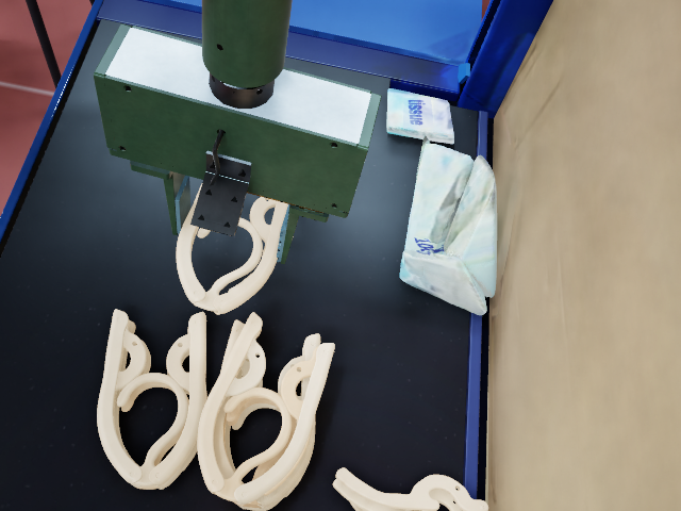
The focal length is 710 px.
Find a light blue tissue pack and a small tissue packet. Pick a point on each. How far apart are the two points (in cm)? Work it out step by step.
Light blue tissue pack: pixel (453, 236), depth ≈ 58.4 cm
Small tissue packet: pixel (403, 112), depth ≈ 67.6 cm
Difference in the image plane ≈ 12.5 cm
Depth difference = 67.6 - 58.4 = 9.2 cm
Distance = √(difference in the image plane² + depth difference²) = √(12.5² + 9.2²) = 15.5 cm
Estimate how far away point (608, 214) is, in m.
0.424
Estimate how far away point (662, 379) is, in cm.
34.4
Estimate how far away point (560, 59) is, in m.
0.561
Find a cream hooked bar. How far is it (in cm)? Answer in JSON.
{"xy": [413, 498], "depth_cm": 50.6}
